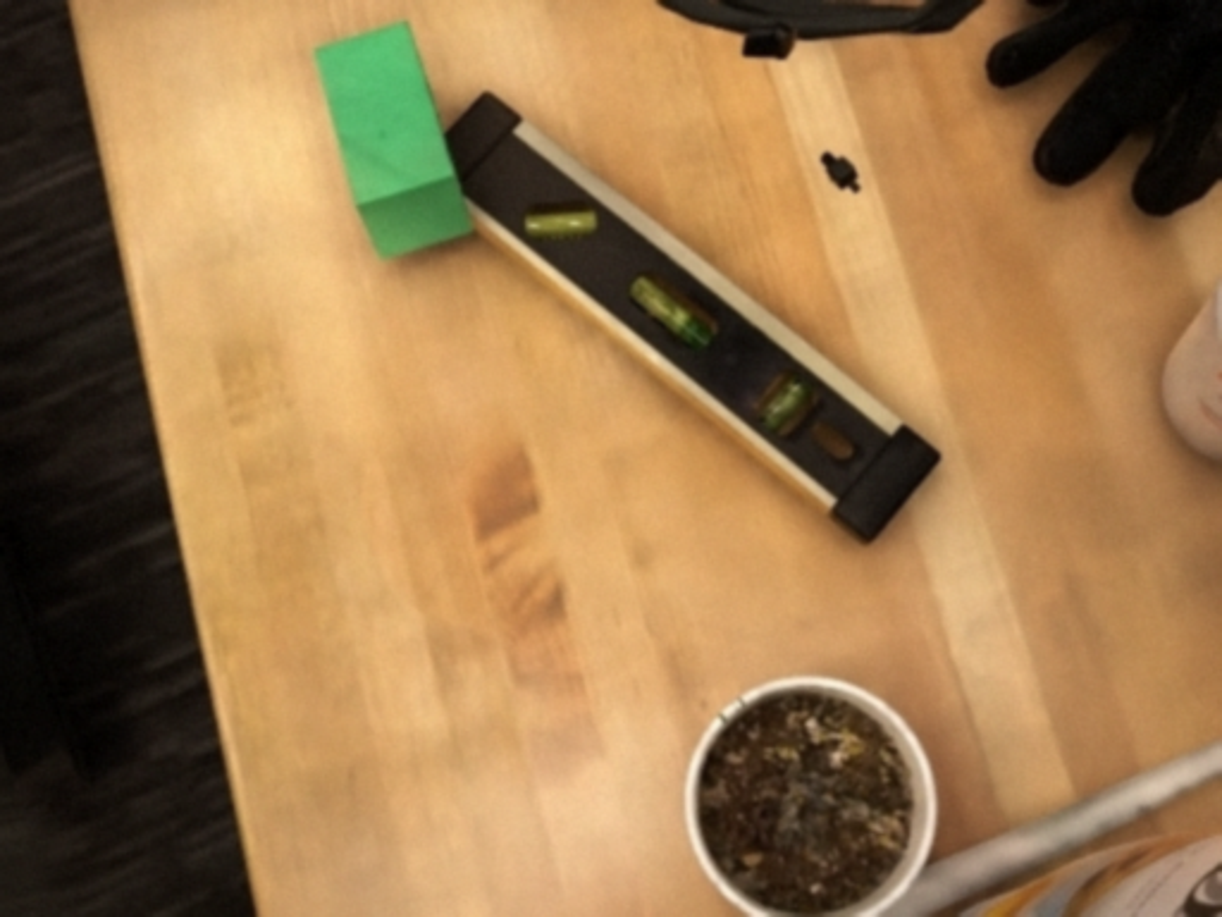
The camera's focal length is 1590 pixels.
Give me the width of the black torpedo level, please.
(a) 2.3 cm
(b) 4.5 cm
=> b
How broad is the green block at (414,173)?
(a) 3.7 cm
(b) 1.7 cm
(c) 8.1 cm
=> a
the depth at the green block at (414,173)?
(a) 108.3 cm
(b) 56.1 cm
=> b
